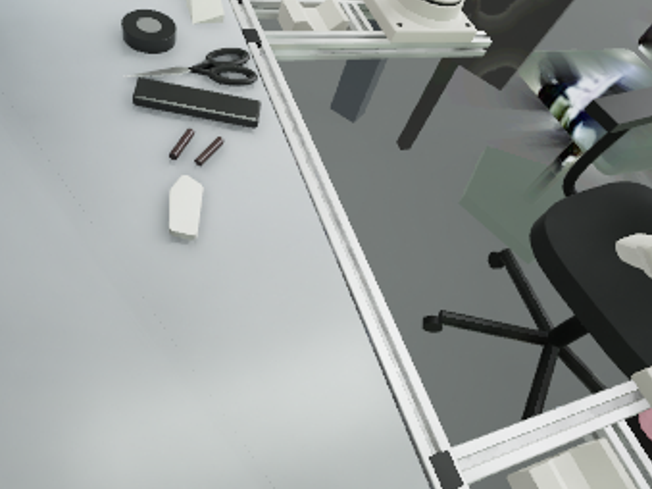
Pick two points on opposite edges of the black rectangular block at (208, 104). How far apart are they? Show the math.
True size ≈ 14.1 cm
Endpoints: (134, 90), (259, 115)
Apparent size = √((259 - 134)² + (115 - 90)²) = 127 px
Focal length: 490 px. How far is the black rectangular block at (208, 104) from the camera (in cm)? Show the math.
Depth = focal length × true size / apparent size = 490 × 14.1 / 127 = 54.4 cm
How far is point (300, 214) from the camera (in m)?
0.516
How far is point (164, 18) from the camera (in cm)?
61.9
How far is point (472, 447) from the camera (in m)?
0.417
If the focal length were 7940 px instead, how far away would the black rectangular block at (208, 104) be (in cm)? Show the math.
Depth = focal length × true size / apparent size = 7940 × 14.1 / 127 = 881.5 cm
